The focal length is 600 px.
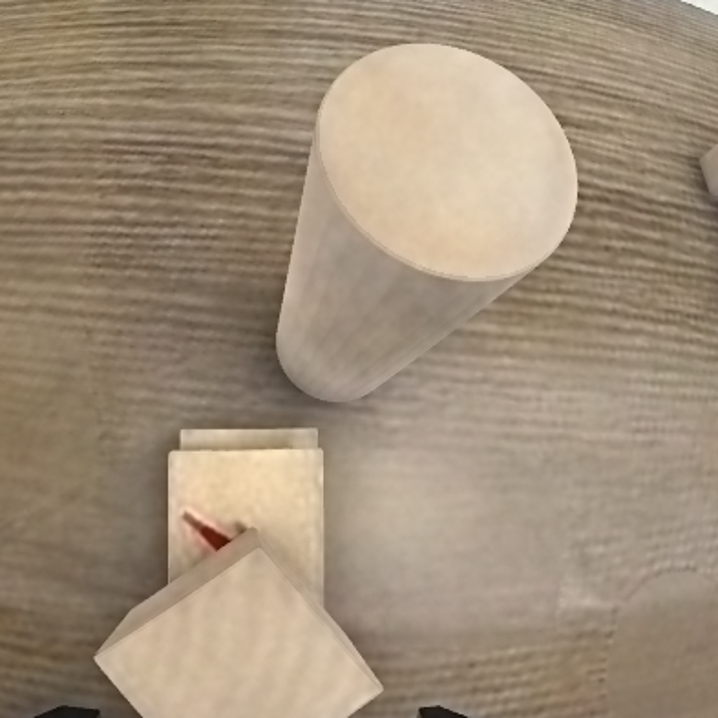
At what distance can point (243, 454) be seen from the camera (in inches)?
4.28

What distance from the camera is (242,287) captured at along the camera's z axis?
0.479 feet

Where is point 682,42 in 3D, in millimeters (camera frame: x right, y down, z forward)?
(139, -126, 199)

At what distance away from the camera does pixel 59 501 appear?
12.8 centimetres

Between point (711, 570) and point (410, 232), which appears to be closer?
point (410, 232)

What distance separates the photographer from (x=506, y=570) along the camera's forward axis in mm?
144

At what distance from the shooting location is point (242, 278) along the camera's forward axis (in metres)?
0.147

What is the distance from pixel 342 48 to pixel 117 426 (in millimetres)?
129

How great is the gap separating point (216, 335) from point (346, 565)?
0.211ft

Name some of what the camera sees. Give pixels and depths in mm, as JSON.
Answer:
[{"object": "cylinder", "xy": [428, 227], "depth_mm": 57}, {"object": "wooden cube", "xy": [260, 634], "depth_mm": 74}]

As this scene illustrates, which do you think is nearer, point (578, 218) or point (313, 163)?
point (313, 163)

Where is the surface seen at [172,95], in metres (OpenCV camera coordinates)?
(-0.052, -0.076, 0.154)

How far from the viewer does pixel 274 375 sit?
0.470 feet

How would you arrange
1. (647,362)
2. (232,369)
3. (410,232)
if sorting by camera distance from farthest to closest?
(647,362) > (232,369) > (410,232)

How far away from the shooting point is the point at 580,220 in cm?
16.8

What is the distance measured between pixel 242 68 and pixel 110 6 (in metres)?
0.053

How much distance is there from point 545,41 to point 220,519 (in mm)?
185

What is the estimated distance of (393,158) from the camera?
58mm
